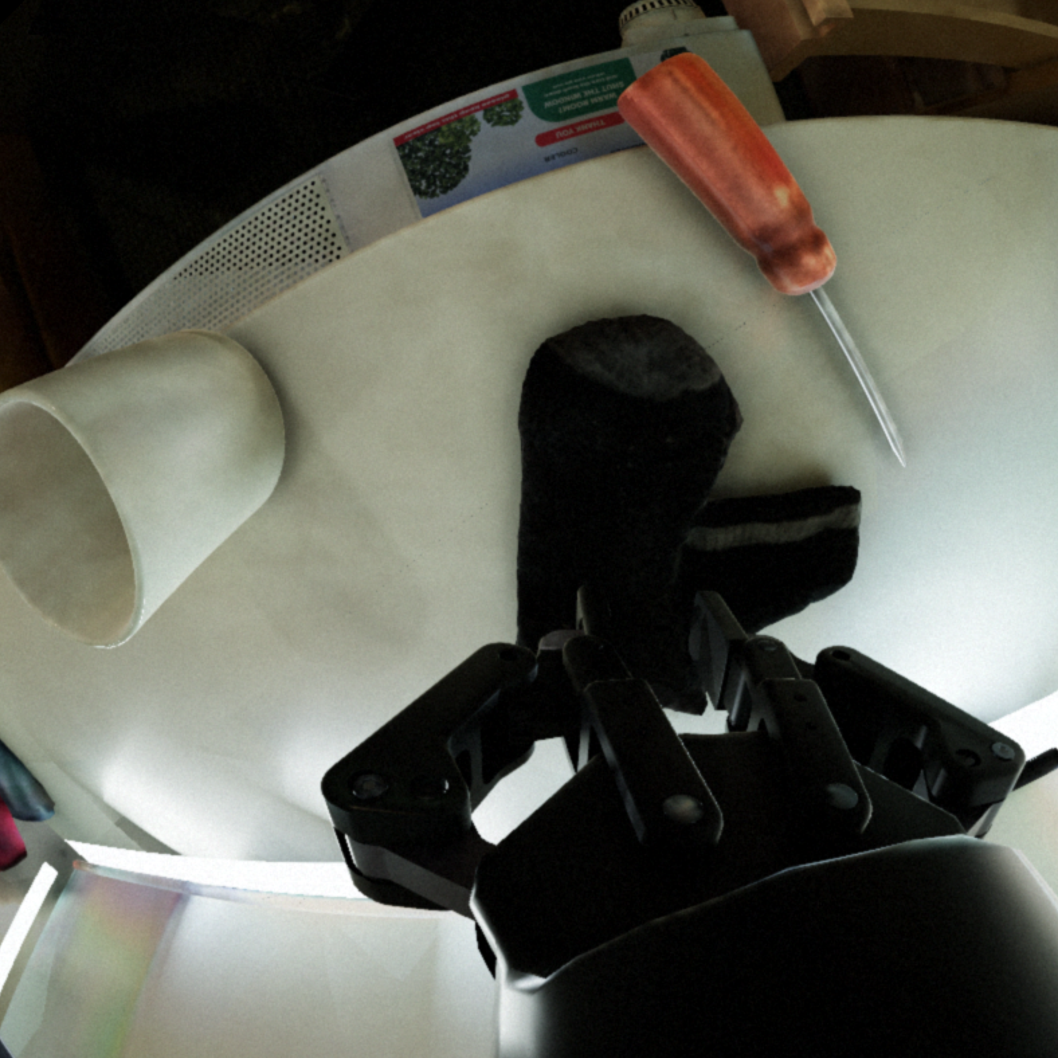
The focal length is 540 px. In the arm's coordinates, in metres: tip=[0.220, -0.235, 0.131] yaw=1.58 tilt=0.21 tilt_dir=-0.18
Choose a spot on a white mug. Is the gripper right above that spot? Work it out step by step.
White mug: at (90, 516)
Going straight down, the gripper lands at: (638, 561)
Gap right in the image ≈ -0.226 m
Gap up in the image ≈ 0.025 m
Image right, in the arm's axes = (cos(yaw), sin(yaw)) = (cos(1.58), sin(1.58)) = (-0.009, 1.000)
Image up, in the arm's axes = (-sin(yaw), cos(yaw)) = (-1.000, -0.009)
Move = gap right × image right + gap up × image up = -0.226 × (-0.009, 1.000) + 0.025 × (-1.000, -0.009) = (-0.023, -0.226) m
New position = tip + move = (0.220, -0.235) + (-0.023, -0.226) = (0.197, -0.461) m
Distance to move = √((-0.023)² + (-0.226)²) = 0.227 m
Lined up (within 0.02 m)? 0.227 ≥ 0.02, so no
